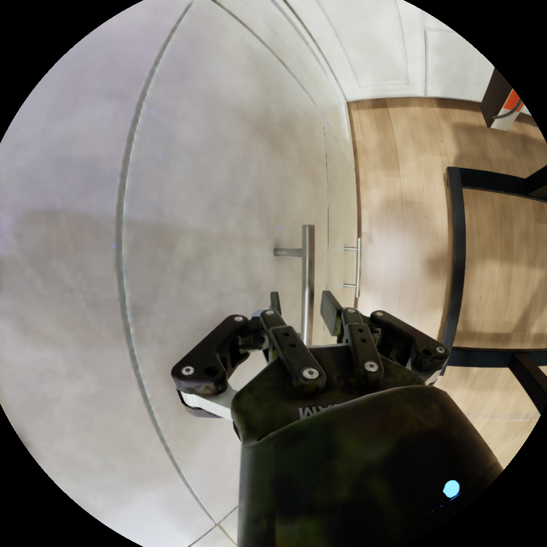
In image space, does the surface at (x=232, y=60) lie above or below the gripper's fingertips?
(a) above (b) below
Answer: (a) above
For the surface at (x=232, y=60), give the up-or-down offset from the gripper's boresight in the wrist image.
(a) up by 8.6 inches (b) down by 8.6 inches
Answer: (a) up by 8.6 inches
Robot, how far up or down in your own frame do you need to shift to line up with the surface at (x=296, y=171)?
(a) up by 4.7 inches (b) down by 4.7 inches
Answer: (a) up by 4.7 inches
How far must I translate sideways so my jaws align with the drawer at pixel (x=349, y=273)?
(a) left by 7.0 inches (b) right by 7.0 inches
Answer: (b) right by 7.0 inches
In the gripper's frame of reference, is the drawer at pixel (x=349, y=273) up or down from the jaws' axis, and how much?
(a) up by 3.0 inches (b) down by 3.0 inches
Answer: (b) down by 3.0 inches
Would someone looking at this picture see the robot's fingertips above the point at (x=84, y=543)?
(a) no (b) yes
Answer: (b) yes
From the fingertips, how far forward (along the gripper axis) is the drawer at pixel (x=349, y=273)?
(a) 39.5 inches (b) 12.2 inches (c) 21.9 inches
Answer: (b) 12.2 inches
